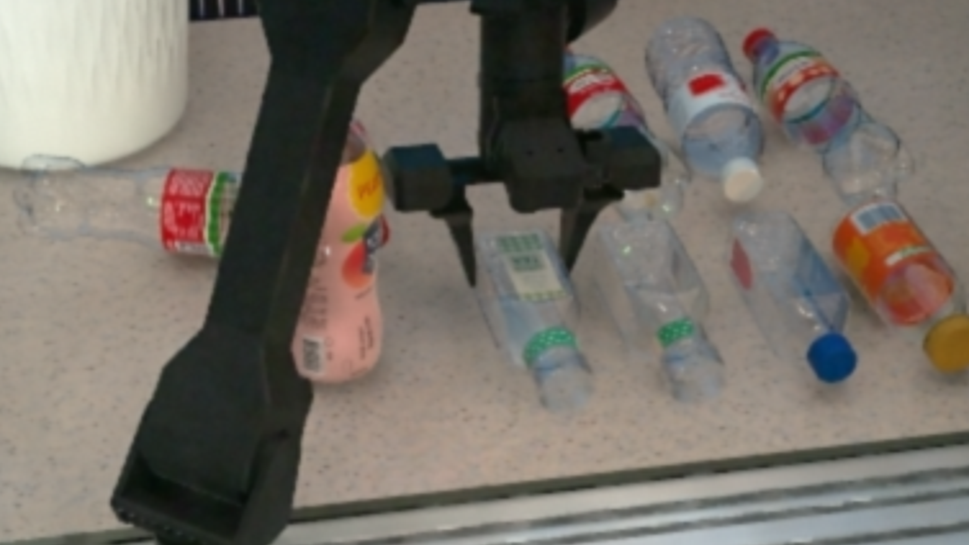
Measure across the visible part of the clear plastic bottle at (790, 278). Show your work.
True size ≈ 6.3 cm
Opposite edges: (745, 306), (823, 259)
Size in pixels = √((823 - 745)² + (306 - 259)²) = 91 px
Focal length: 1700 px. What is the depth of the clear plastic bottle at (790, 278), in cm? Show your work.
Distance from the camera = focal length × true size / size in pixels = 1700 × 6.3 / 91 = 117.7 cm
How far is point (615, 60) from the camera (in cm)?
153.2
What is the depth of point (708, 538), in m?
1.045
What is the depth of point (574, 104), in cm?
136.4
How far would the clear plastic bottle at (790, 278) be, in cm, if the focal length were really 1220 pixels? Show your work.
Distance from the camera = focal length × true size / size in pixels = 1220 × 6.3 / 91 = 84.5 cm
